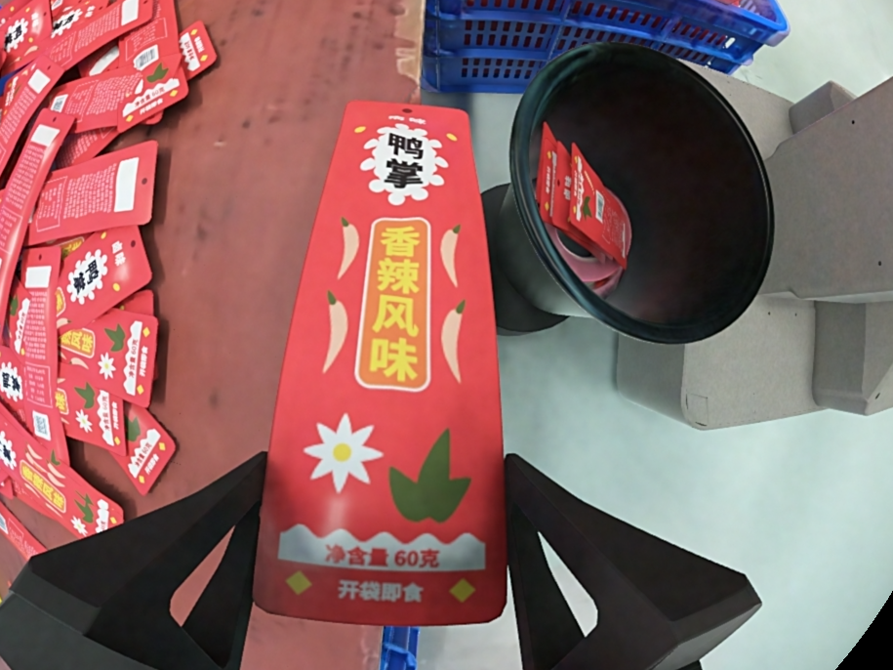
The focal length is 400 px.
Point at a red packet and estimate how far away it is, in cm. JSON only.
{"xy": [382, 492], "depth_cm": 9.1}
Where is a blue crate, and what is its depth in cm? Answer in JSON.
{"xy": [444, 70], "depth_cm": 62.5}
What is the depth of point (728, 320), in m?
0.231
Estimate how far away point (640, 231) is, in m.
0.461
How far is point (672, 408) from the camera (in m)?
0.389
